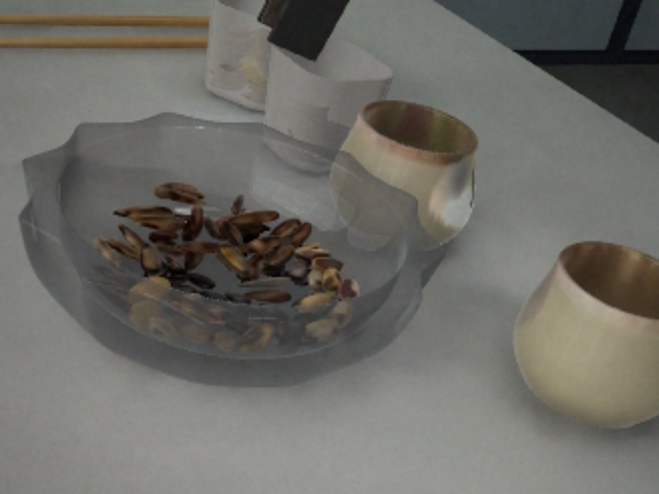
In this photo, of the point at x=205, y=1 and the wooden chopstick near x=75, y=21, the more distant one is the point at x=205, y=1.
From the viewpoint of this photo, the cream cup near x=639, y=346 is 436 mm away.
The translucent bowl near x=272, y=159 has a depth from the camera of 528 mm.
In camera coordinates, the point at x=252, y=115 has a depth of 678 mm.
